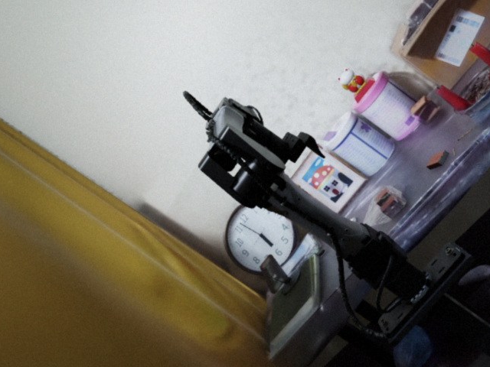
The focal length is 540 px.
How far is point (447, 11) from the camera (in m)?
1.444
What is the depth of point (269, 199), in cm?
93.4
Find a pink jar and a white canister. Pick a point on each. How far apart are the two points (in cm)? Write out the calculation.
Pink jar: pixel (390, 113), depth ≈ 157.8 cm
White canister: pixel (367, 157), depth ≈ 163.8 cm
Gap across the image ≈ 13.0 cm
Depth gap = 163.8 - 157.8 = 6.0 cm
Straight-line distance = sqrt(gap across the image^2 + depth gap^2) = sqrt(13.0^2 + 6.0^2) = 14.3 cm
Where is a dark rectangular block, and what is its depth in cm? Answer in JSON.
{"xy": [272, 275], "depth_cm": 166.5}
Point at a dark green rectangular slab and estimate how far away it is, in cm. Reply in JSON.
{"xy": [294, 312], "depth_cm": 147.4}
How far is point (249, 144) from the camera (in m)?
0.909
